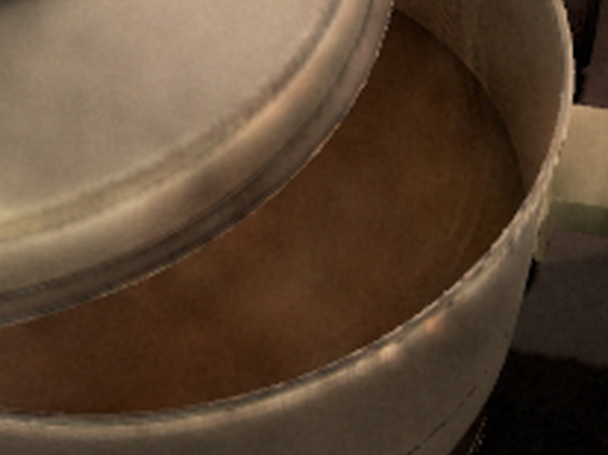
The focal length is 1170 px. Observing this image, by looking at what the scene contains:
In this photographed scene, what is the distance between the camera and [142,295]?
26.2 centimetres

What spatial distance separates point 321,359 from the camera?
9.84 inches

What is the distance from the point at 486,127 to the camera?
0.927 ft

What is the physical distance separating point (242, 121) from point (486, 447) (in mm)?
180

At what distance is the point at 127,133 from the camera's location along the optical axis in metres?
0.187

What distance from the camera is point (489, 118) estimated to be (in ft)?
0.932

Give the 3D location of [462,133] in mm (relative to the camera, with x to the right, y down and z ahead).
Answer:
(39, -23, 282)

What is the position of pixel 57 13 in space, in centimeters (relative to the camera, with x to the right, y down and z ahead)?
(-4.1, -3.6, 19.7)

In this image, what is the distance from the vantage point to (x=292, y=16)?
201 millimetres

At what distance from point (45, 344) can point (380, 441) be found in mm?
80

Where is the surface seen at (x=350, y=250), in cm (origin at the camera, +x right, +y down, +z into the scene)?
(1.1, 0.5, 26.5)

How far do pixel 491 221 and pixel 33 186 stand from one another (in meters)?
0.120

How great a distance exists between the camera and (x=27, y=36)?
19.4 centimetres

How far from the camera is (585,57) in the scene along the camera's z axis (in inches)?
16.07

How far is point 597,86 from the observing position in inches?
16.24
